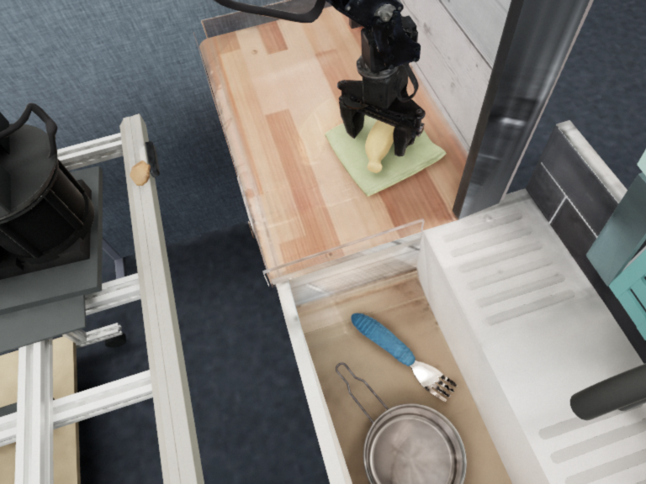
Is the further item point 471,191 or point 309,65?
point 309,65

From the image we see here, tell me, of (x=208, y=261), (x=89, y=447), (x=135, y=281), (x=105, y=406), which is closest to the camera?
(x=105, y=406)

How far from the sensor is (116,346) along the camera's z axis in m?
1.04

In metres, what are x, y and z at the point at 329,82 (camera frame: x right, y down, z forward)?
(0.008, -0.205, 0.612)

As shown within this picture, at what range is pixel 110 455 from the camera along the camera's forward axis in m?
0.94

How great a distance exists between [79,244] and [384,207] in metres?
0.30

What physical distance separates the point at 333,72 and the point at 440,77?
0.483ft

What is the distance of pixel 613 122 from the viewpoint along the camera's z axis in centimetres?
123.9

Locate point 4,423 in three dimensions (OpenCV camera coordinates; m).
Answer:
(-0.281, 0.160, 0.428)

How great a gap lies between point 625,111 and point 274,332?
1.09 metres

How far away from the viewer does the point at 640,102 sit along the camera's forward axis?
4.154ft

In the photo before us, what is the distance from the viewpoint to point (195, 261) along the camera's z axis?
44.73 inches

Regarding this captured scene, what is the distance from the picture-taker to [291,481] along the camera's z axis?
88.3 centimetres

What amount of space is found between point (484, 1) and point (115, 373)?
969 millimetres

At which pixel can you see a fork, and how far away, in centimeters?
(368, 327), 53.6 centimeters

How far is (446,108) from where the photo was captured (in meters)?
0.56

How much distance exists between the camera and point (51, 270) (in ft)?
1.52

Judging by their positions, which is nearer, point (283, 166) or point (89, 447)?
point (283, 166)

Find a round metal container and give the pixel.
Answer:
[405,442]
